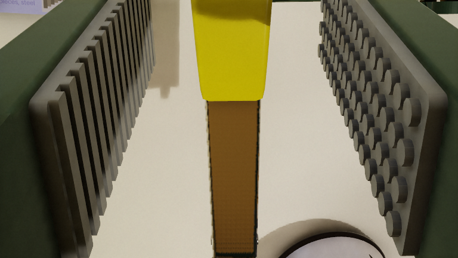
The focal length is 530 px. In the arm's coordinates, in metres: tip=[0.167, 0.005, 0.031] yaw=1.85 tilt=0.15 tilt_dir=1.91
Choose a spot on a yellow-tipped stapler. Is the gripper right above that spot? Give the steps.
Yellow-tipped stapler: at (233, 61)
Going straight down, the gripper lands at: (229, 5)
Gap right in the picture: about 0.001 m
Gap up in the picture: about -0.015 m
Picture right, in the arm's axes = (cos(yaw), sin(yaw)) = (cos(1.85), sin(1.85)) = (-0.276, 0.961)
Picture up, in the arm's axes = (-sin(yaw), cos(yaw)) = (-0.961, -0.276)
Move = gap right * picture right + gap up * picture up = 0.001 * (-0.276, 0.961) + (-0.015) * (-0.961, -0.276) = (0.014, 0.005) m
New position = tip + move = (0.167, 0.005) + (0.014, 0.005) = (0.181, 0.010) m
Distance to move = sqrt(0.014^2 + 0.005^2) = 0.015 m
Lined up (within 0.02 m)? 0.015 < 0.02, so yes
